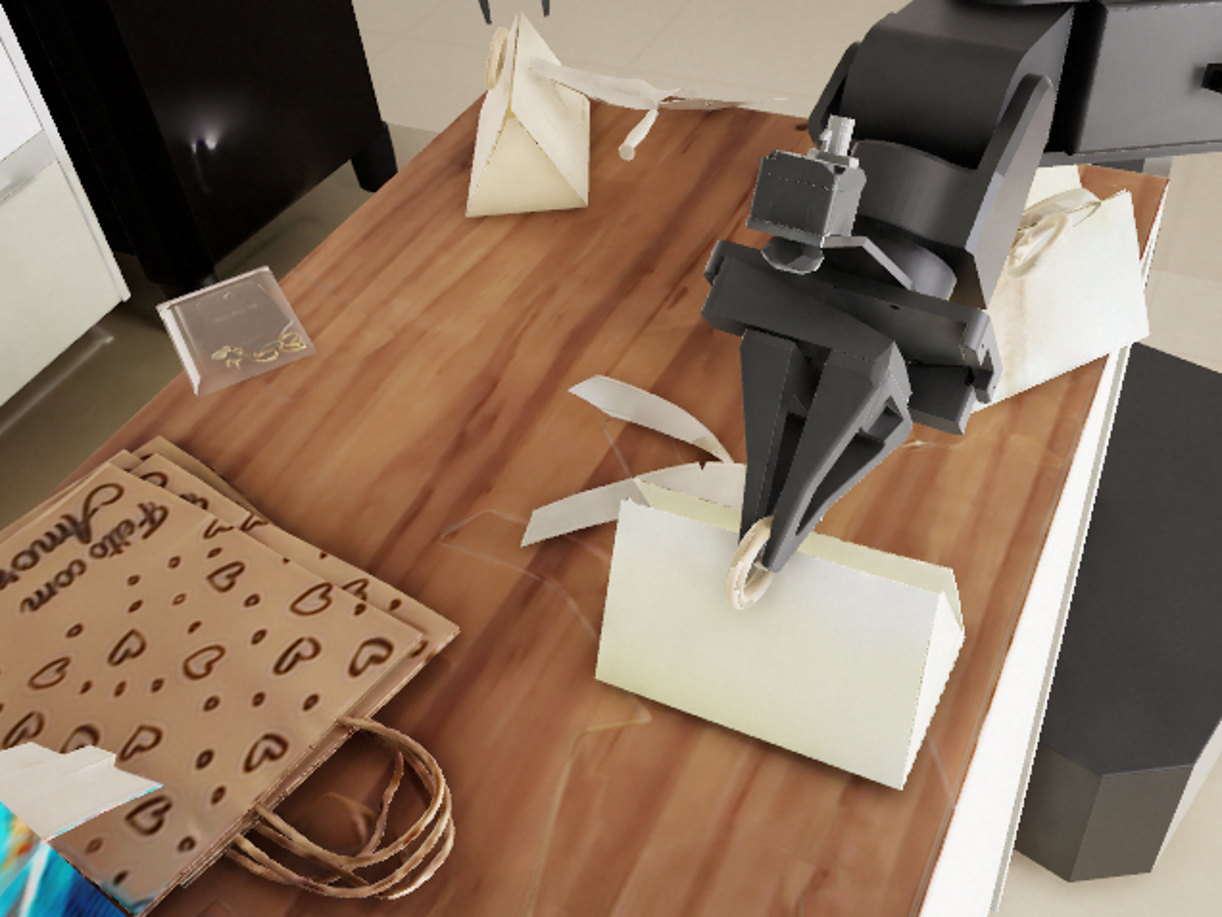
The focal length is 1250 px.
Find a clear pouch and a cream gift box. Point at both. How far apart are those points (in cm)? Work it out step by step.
Clear pouch: at (262, 337), depth ≈ 67.5 cm
Cream gift box: at (742, 635), depth ≈ 46.8 cm
Difference in the image plane ≈ 27.6 cm
Depth difference = 67.5 − 46.8 = 20.7 cm
Total distance = √(difference in the image plane² + depth difference²) = √(27.6² + 20.7²) = 34.5 cm
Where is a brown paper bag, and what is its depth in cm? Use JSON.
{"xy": [394, 600], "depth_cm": 52.5}
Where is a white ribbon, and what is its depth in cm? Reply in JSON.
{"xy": [642, 87], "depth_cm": 80.1}
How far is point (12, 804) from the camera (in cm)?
35.7
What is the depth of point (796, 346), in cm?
42.7
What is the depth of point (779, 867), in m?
0.440
